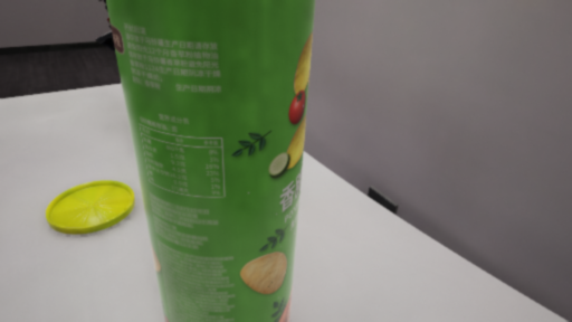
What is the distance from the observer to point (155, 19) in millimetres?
97

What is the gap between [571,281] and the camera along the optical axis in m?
0.54

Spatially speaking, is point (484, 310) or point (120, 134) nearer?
point (484, 310)

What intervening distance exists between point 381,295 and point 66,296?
0.722 feet

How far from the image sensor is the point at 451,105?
64.3cm

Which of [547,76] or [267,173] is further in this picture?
[547,76]

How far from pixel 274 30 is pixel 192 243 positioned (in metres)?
0.08

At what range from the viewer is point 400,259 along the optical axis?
0.980 feet

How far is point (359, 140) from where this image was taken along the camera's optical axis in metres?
0.88

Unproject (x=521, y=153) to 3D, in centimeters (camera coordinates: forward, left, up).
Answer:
(55.9, -35.6, 1.1)

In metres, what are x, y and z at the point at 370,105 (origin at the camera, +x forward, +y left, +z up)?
(0.818, -0.187, 0.123)

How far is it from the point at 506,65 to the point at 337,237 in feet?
1.38

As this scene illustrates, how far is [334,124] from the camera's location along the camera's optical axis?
0.95 metres

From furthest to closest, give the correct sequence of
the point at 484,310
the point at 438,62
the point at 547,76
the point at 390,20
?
the point at 390,20 → the point at 438,62 → the point at 547,76 → the point at 484,310

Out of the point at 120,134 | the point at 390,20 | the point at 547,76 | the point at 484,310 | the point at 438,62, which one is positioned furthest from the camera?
the point at 390,20

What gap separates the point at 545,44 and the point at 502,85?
7.9cm

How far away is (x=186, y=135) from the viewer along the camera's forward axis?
0.367 feet

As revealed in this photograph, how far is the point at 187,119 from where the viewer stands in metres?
0.11

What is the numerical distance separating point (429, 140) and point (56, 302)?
636mm

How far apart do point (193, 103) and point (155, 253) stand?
76 millimetres

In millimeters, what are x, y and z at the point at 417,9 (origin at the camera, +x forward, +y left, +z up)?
(660, -235, 270)

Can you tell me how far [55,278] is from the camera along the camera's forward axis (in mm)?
266
